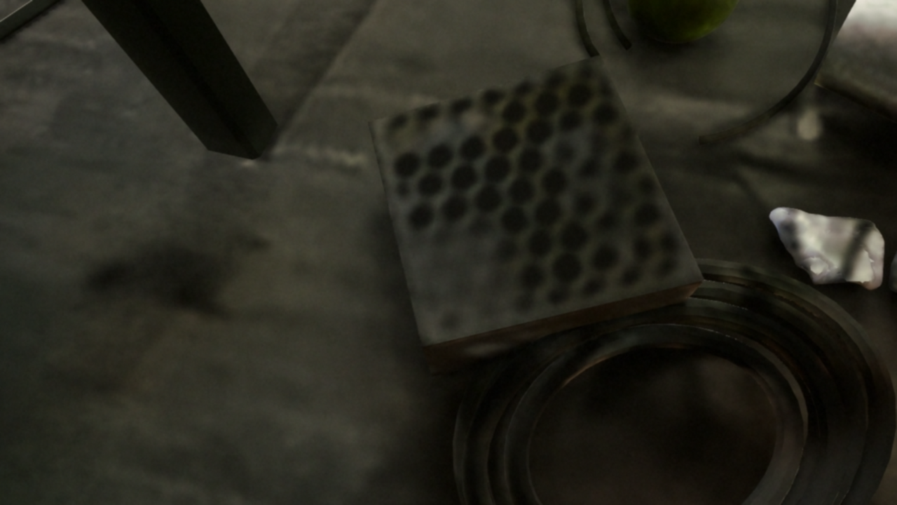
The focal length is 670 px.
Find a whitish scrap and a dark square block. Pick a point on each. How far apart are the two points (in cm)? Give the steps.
Whitish scrap: at (834, 261), depth ≈ 35.0 cm
Dark square block: at (542, 165), depth ≈ 33.7 cm
Gap in the image plane ≈ 16.2 cm
Depth gap = 35.0 − 33.7 = 1.3 cm
Distance = √(gap in the image plane² + depth gap²) = √(16.2² + 1.3²) = 16.3 cm
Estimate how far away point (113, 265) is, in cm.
41.4
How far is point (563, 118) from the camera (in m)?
0.346
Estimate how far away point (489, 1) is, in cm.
46.5
